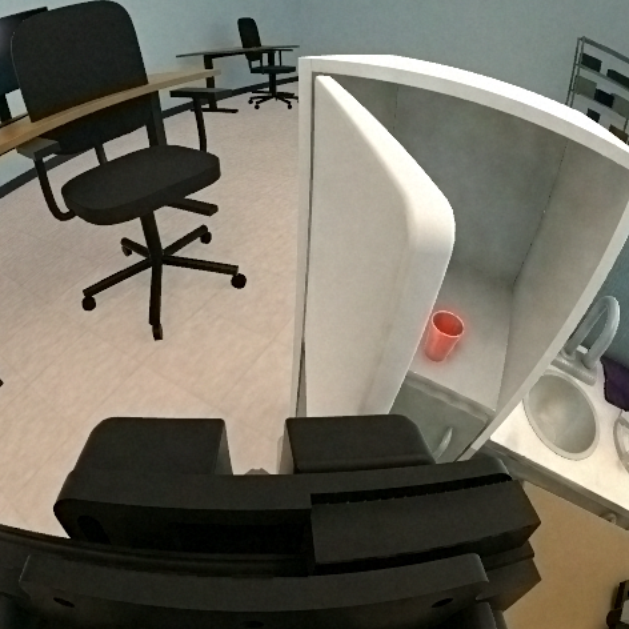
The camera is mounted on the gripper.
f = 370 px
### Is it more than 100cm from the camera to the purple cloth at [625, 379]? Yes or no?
no

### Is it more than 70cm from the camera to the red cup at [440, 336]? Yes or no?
no

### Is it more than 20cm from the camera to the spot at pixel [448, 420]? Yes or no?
yes

